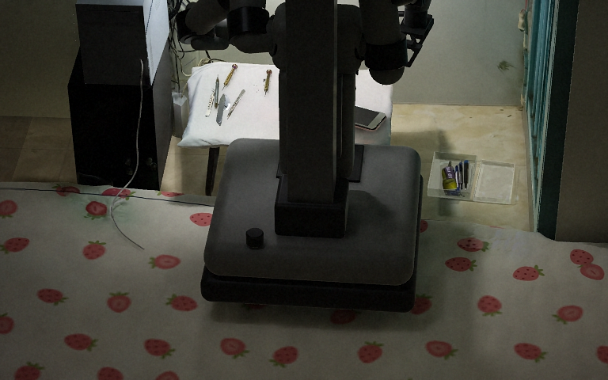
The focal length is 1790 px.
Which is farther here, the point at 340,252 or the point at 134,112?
the point at 134,112

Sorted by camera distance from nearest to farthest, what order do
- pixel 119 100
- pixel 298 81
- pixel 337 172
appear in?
1. pixel 298 81
2. pixel 337 172
3. pixel 119 100

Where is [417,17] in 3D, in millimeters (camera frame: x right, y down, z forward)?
(277, -420, 4367)

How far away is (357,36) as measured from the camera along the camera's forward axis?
153.94 inches

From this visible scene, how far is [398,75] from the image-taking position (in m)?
3.945

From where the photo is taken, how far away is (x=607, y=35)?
402.7 centimetres

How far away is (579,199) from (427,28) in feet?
1.843

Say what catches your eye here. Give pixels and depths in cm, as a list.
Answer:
- clear plastic box (488, 186): 468.6 cm
- black display panel (362, 115): 451.0 cm
- teal folding door (544, 29): 455.5 cm
- glue tube (449, 183): 467.9 cm

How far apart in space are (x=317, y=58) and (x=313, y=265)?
1.645 feet

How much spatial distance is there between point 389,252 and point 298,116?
38.3cm

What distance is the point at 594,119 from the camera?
13.661 feet

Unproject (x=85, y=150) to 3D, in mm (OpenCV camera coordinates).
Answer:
(-561, -101, 4607)

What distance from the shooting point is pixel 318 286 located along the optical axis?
4.039m

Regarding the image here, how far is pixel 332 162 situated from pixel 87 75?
0.833 metres

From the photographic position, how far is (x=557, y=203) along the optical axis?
432.4cm

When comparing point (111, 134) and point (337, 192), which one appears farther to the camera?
point (111, 134)

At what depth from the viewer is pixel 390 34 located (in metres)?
3.891

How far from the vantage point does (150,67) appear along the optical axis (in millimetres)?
4459
